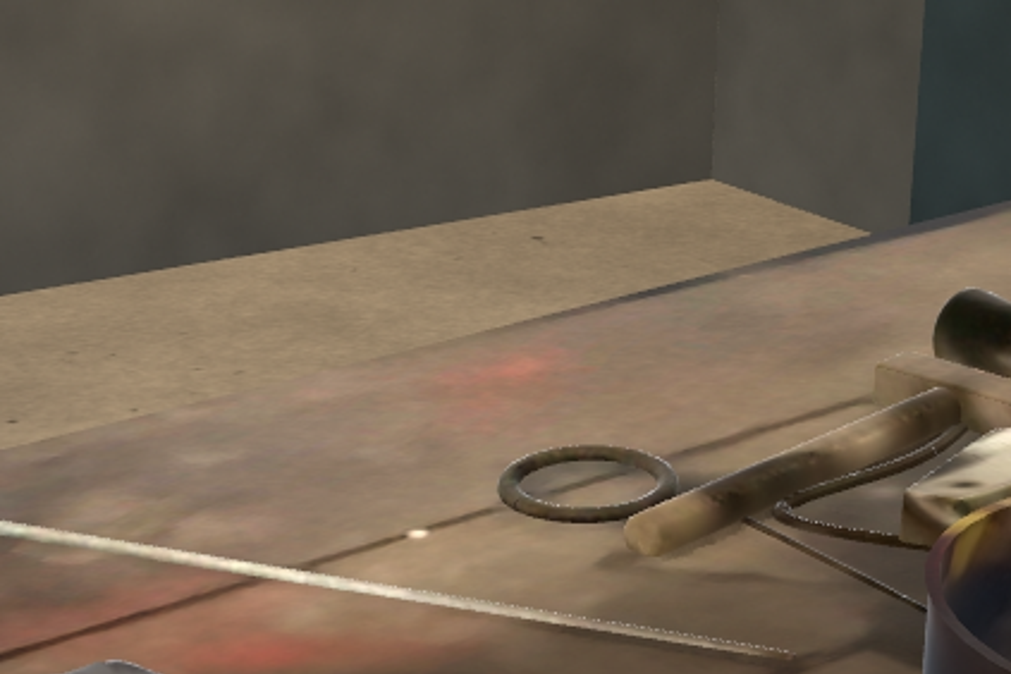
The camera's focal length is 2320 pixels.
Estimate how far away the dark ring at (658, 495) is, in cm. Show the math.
Real size ≈ 6.1 cm
Edges: (497, 483), (678, 483)
Size in the image = 678 - 497 = 181 px
Distance = focal length × real size / size in the image = 2320 × 6.1 / 181 = 78.2 cm
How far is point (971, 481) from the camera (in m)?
0.619
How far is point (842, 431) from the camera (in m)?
0.797
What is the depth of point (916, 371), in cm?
84.8
